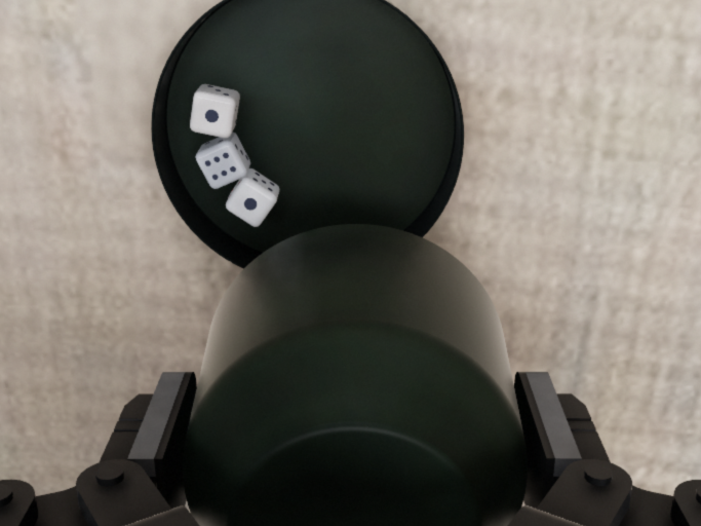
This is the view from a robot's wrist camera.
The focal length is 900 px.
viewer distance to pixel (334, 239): 21 centimeters
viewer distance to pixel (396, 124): 25 centimeters
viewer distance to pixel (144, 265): 27 centimeters
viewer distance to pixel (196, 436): 18 centimeters
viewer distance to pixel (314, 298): 18 centimeters
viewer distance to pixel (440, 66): 24 centimeters
